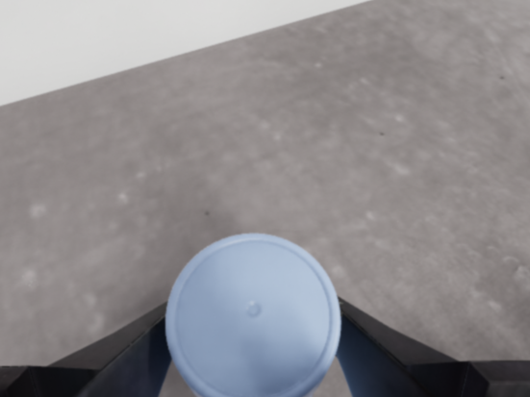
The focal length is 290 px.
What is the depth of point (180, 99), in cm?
37.5
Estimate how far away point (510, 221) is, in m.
0.274
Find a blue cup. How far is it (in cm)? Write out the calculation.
Pixel: (243, 291)
Endpoints: (175, 282), (326, 374)
Size in the image = √((326 − 175)² + (374 − 282)²) = 177 px
Actual size ≈ 5.4 cm
Depth = focal length × actual size ÷ size in the image = 290 × 5.4 ÷ 177 = 8.8 cm
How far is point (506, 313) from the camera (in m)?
0.228
